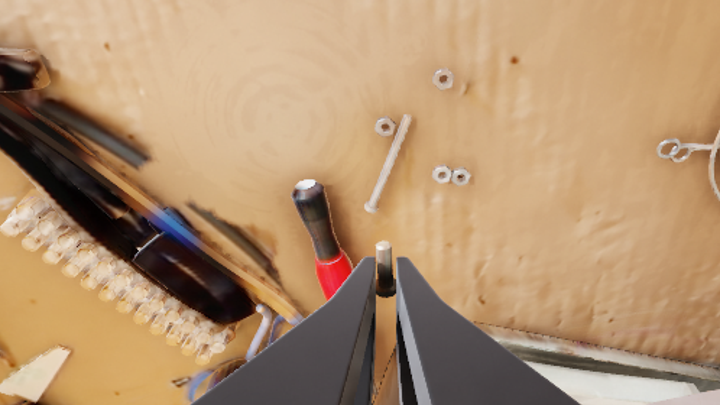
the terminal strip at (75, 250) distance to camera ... 20.9cm.
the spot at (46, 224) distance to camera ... 19.5cm.
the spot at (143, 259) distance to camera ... 21.0cm.
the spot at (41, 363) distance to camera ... 25.7cm.
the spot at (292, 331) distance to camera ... 8.0cm.
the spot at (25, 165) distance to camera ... 18.9cm.
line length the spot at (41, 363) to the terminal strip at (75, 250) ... 9.1cm.
